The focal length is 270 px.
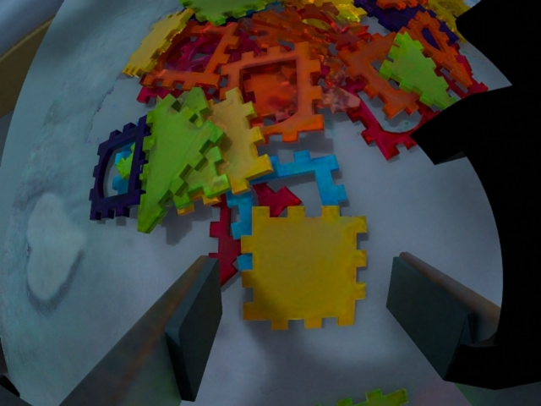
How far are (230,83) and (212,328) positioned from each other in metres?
0.110

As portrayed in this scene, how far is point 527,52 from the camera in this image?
1.0 centimetres

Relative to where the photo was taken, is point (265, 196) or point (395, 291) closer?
point (395, 291)

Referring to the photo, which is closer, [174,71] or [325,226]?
[325,226]

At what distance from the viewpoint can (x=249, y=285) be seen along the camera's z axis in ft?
0.333

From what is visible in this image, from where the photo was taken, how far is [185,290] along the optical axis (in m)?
0.060

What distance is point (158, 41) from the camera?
12.7 centimetres

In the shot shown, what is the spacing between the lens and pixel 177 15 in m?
0.128

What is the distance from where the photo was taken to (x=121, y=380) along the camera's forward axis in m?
0.028

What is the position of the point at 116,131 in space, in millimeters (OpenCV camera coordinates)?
(-87, -40, 128)

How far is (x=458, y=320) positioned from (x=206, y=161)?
0.104 m

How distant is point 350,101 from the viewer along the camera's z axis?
0.120m

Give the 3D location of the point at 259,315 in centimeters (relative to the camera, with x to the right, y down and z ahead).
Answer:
(-0.4, 4.6, 10.1)

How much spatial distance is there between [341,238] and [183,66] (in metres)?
0.123

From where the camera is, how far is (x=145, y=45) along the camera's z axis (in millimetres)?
139

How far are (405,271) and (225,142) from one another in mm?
88

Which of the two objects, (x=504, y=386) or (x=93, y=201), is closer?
(x=504, y=386)
